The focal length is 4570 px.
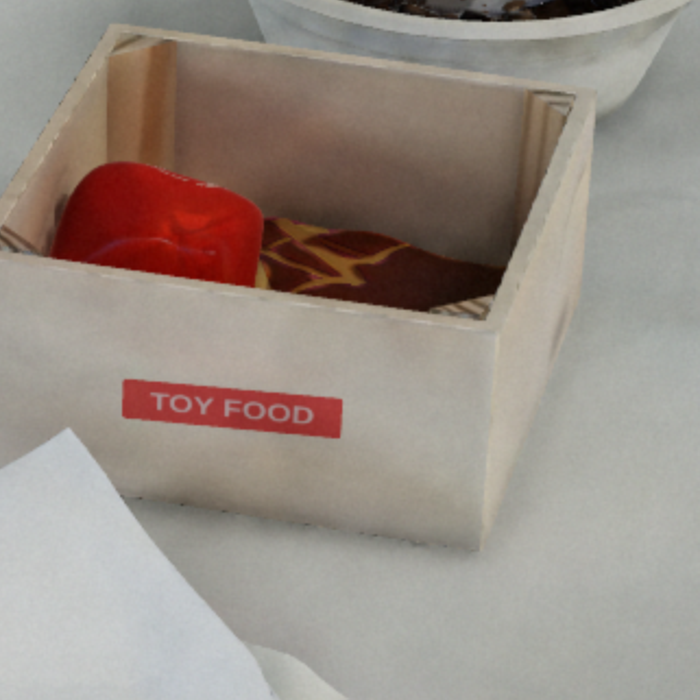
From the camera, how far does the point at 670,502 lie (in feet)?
3.723

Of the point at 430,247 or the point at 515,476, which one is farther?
the point at 430,247

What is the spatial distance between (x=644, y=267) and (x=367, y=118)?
0.298ft

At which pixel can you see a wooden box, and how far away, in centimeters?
(160, 380), 110.5 centimeters

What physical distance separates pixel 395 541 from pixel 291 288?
3.95 inches

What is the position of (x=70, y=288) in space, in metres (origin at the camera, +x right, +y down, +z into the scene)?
(-0.067, -0.015, 1.098)

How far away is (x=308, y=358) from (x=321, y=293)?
0.095 meters

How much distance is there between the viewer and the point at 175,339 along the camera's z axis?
109.8 cm

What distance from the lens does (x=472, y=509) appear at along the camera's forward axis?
1104 mm

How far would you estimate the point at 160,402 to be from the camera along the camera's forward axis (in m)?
1.108

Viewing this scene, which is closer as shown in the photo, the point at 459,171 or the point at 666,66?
the point at 459,171

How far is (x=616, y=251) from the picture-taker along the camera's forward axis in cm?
124.3

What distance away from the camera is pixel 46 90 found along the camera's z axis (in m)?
1.310

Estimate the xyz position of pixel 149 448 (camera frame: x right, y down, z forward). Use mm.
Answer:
(-49, 24, 1115)

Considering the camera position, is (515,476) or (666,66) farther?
(666,66)

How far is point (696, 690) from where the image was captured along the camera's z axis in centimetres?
106.5

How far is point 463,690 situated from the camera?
41.76 inches

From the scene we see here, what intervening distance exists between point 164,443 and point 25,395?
3.6 centimetres
